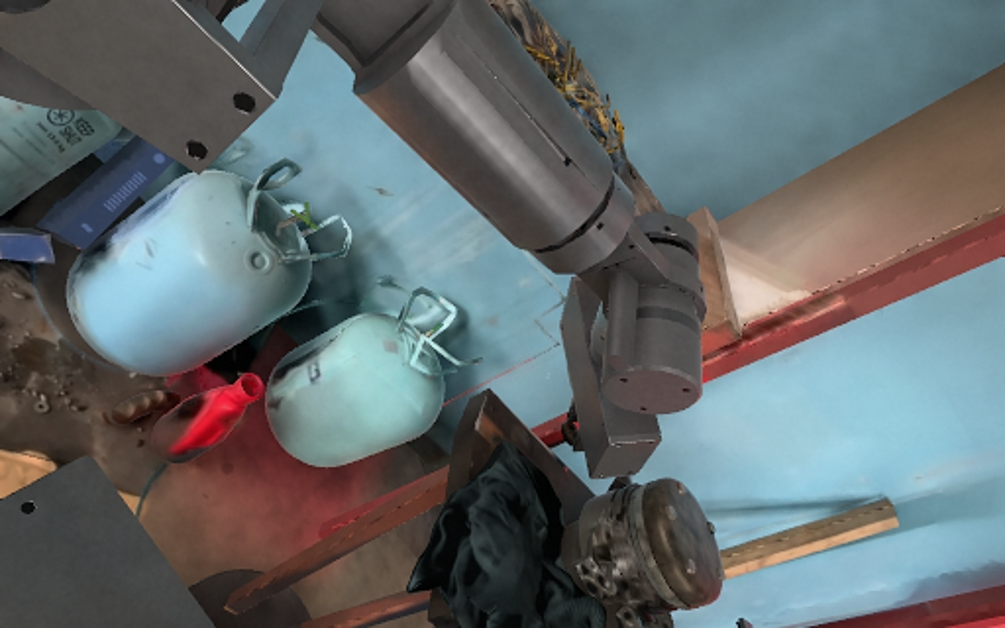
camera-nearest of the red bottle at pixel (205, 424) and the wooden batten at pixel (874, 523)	red bottle
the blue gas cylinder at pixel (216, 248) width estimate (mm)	238
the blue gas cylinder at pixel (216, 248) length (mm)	338
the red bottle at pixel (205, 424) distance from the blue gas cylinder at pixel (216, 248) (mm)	273
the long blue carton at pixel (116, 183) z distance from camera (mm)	881
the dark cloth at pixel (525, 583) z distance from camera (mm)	538
